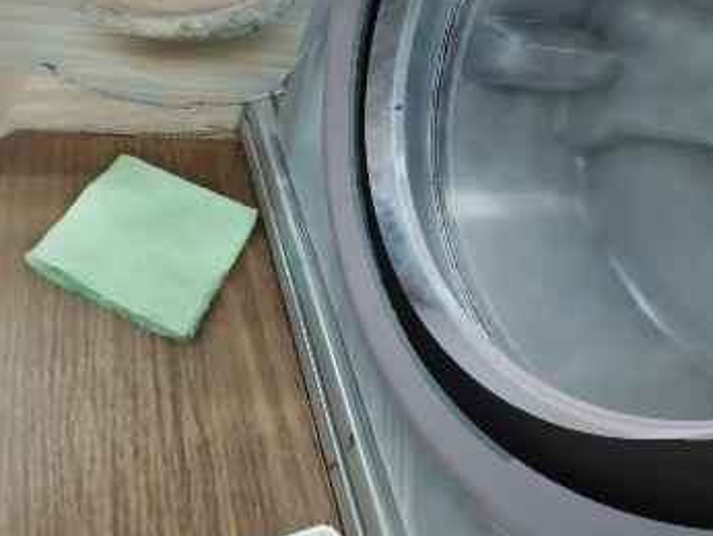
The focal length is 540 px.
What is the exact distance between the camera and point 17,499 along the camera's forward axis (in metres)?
0.23

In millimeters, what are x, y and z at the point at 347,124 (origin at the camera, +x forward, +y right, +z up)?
(226, -7, 64)

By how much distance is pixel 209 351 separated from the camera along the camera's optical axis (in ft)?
0.97

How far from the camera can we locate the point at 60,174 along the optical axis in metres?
0.32

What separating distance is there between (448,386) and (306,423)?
120 millimetres

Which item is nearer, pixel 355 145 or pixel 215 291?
pixel 355 145

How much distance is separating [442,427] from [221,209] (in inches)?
8.61

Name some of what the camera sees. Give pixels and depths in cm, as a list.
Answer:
- green cloth [161, 242]: 31.5 cm

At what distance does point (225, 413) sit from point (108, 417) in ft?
0.18

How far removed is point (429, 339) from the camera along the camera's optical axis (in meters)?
0.20

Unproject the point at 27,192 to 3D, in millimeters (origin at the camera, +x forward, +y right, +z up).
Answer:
(304, -205, 48)

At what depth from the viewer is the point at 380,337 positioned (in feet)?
0.68

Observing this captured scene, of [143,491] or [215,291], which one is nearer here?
[143,491]

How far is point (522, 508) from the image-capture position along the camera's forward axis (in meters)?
0.15

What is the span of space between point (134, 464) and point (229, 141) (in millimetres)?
235

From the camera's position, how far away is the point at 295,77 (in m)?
0.32

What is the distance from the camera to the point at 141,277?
0.973 feet

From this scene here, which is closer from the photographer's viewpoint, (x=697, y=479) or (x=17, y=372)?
(x=697, y=479)
